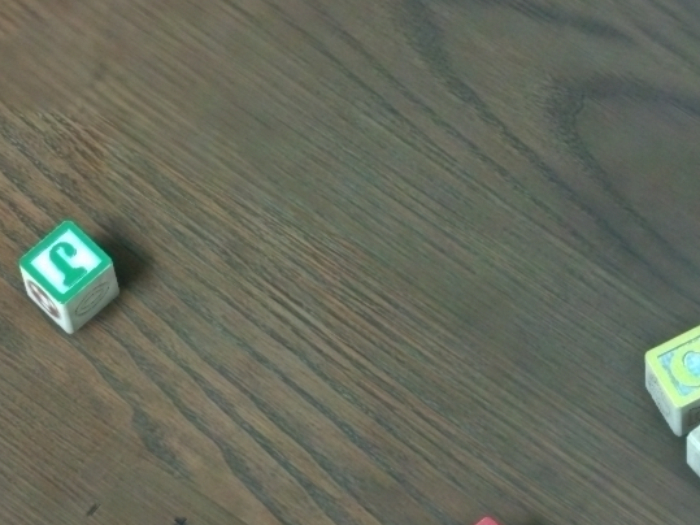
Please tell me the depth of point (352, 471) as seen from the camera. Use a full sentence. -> The scene depth at point (352, 471) is 1.97 m.
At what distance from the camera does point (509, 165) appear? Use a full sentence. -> As far as I can tell, point (509, 165) is 2.03 m from the camera.
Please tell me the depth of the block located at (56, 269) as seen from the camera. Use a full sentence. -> The image puts the block located at (56, 269) at a depth of 1.99 m.
